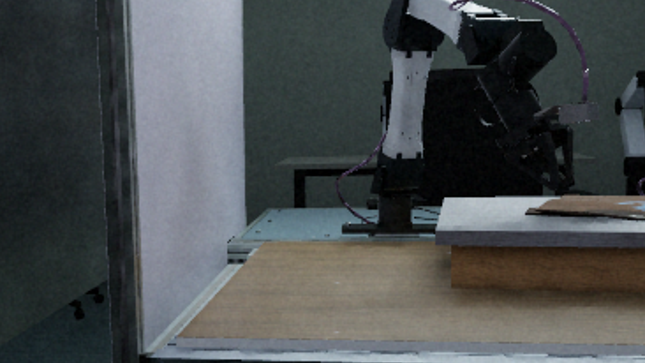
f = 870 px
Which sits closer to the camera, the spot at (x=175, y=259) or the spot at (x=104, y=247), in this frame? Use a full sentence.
The nearer to the camera, of the spot at (x=175, y=259) and the spot at (x=104, y=247), is the spot at (x=175, y=259).
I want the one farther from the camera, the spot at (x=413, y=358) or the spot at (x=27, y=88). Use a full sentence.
Of the pair the spot at (x=413, y=358) and the spot at (x=27, y=88), the one farther out is the spot at (x=27, y=88).
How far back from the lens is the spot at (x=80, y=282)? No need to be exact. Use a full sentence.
Measured from the camera, the spot at (x=80, y=282) is 1.5 meters away.
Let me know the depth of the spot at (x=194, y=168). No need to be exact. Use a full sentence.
Along the camera's viewing axis, the spot at (x=194, y=168) is 1.4 meters out.
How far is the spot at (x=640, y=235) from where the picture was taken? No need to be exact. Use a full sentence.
The spot at (x=640, y=235) lies at roughly 1.1 meters from the camera.
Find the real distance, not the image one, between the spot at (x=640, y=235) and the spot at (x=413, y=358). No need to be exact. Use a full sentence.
Between the spot at (x=640, y=235) and the spot at (x=413, y=358), the distance is 0.4 meters.
